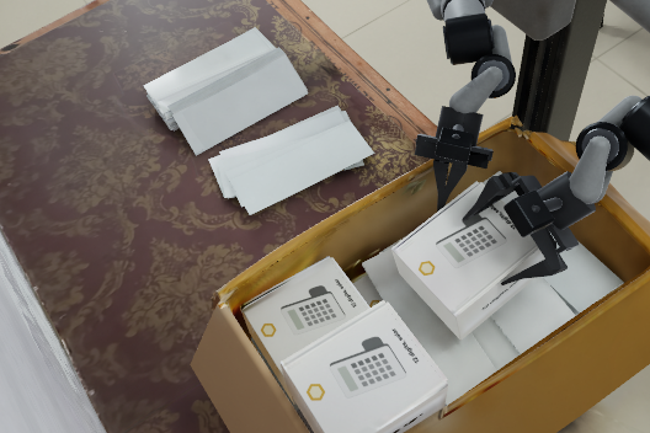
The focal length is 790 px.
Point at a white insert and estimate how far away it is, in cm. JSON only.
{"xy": [254, 193], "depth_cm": 140.8}
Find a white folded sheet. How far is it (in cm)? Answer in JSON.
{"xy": [220, 62], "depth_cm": 158.7}
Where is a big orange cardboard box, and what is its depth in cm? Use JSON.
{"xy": [616, 353], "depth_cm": 101.4}
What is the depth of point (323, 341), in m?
0.951
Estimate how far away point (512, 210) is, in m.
0.890
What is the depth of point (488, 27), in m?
1.040
